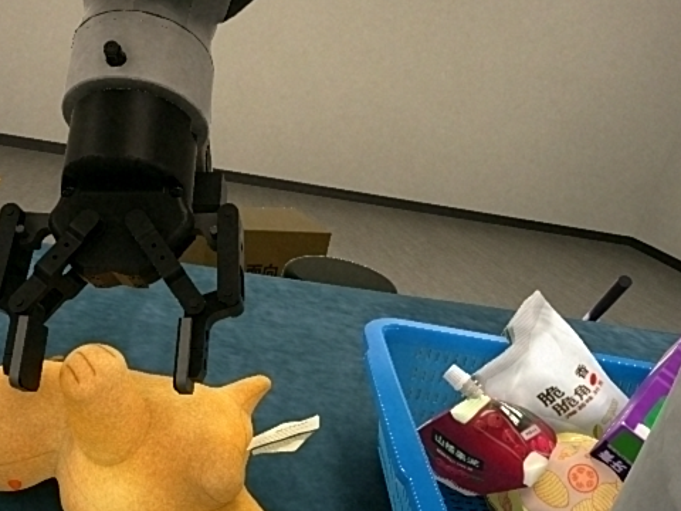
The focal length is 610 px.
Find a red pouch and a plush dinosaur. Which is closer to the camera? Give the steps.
Red pouch: at (468, 460), depth ≈ 42.9 cm
Plush dinosaur: at (115, 469), depth ≈ 33.8 cm
Depths: 33.8 < 42.9
Closer: plush dinosaur
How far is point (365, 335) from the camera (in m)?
0.460
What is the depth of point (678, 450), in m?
0.116
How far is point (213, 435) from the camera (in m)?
0.349
